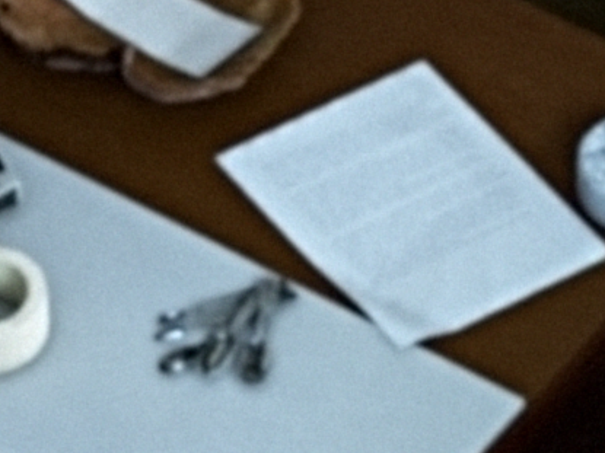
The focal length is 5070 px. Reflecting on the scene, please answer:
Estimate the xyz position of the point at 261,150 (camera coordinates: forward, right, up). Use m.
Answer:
(4.356, -0.035, 0.065)

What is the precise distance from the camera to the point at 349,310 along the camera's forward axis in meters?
4.224

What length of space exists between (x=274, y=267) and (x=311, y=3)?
0.326m

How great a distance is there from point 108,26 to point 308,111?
7.82 inches

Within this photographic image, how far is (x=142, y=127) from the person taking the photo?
4377 mm

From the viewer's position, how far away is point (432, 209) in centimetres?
430.5

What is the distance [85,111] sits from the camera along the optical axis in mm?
4391

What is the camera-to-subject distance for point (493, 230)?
4.287 m

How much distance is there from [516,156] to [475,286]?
0.159 metres

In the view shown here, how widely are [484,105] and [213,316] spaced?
13.81 inches

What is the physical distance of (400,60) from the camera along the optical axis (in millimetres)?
4436

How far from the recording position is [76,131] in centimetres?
437.4

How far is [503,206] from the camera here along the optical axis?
4.308m

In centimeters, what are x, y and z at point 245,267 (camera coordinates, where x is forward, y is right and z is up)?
(424.7, -4.8, -3.4)
